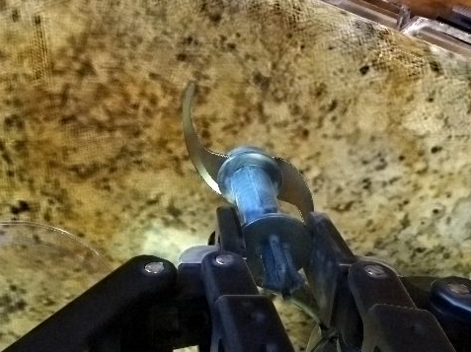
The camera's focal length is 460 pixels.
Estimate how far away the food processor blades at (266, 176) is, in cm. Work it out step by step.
Actual size ≈ 3.3 cm
Endpoints: (225, 199), (292, 163)
Size in pixels = sqrt((292 - 225)^2 + (199 - 163)^2) = 76 px
Depth = focal length * actual size / size in pixels = 460 * 3.3 / 76 = 20.0 cm
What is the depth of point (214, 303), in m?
0.102
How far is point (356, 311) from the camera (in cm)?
12.0
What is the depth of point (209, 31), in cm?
23.8
